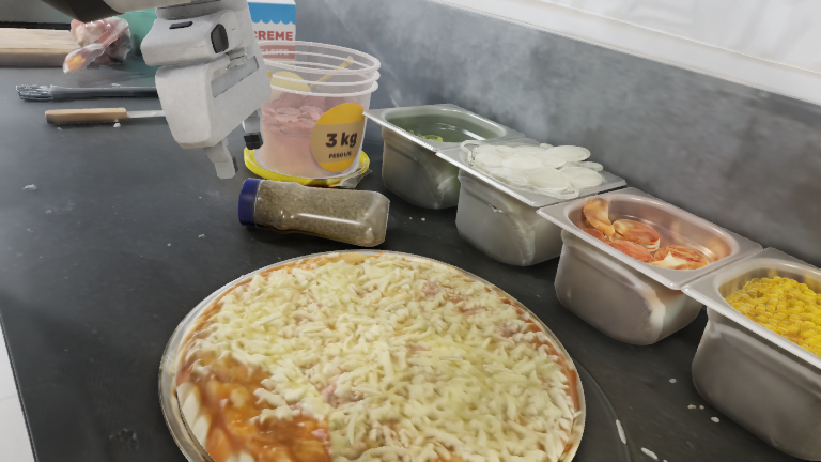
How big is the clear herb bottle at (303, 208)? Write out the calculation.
Physical size ≈ 15.0 cm
Edge pixels: (255, 202), (386, 221)
Apparent size = √((386 - 255)² + (221 - 202)²) = 132 px
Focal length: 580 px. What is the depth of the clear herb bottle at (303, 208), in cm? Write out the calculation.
Depth = focal length × physical size / apparent size = 580 × 15.0 / 132 = 65.9 cm
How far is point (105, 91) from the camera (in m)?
1.033
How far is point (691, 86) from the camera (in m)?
0.628
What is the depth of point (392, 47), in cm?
102.8
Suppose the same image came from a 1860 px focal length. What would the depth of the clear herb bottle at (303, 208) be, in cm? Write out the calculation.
Depth = focal length × physical size / apparent size = 1860 × 15.0 / 132 = 211.4 cm
